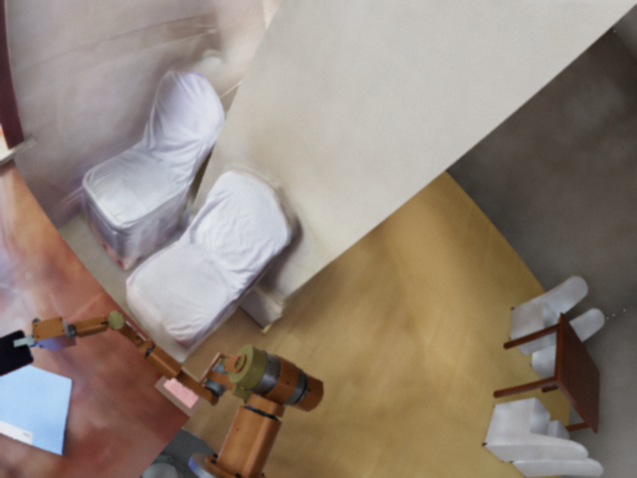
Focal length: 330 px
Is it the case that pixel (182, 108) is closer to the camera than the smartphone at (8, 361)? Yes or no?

No.

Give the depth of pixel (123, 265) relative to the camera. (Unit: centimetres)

161cm.

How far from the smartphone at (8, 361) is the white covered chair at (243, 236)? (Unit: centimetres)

100cm.

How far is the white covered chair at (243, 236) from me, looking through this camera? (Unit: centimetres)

135cm.

